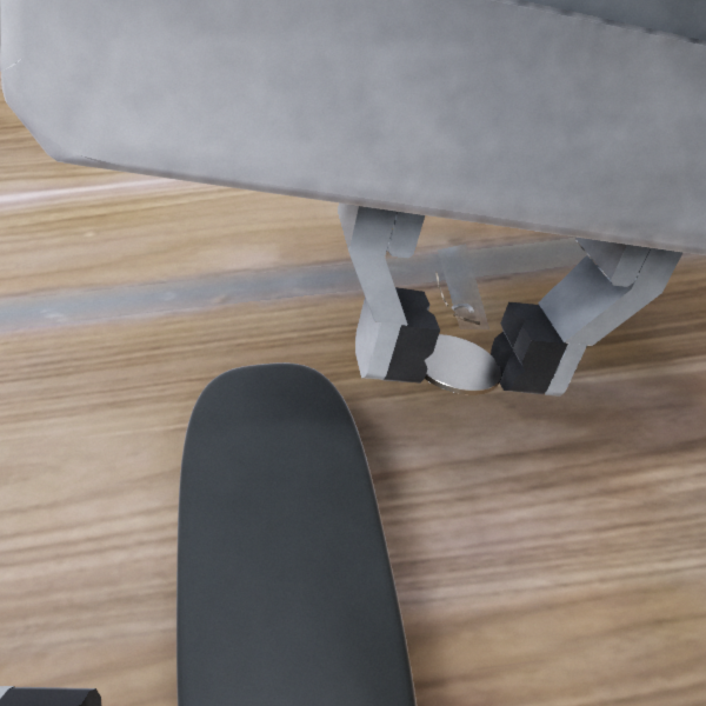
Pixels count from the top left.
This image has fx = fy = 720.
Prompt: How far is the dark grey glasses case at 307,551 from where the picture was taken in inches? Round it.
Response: 7

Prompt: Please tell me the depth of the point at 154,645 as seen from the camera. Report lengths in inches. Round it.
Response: 8

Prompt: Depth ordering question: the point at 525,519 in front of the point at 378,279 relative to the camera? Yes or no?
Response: No.

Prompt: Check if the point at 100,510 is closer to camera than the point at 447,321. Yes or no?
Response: Yes.

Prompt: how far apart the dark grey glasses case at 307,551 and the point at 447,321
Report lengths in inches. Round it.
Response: 6

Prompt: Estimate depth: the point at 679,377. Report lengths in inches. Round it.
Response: 11

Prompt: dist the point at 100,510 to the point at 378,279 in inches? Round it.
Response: 6

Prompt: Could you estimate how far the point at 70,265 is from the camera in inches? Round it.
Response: 14

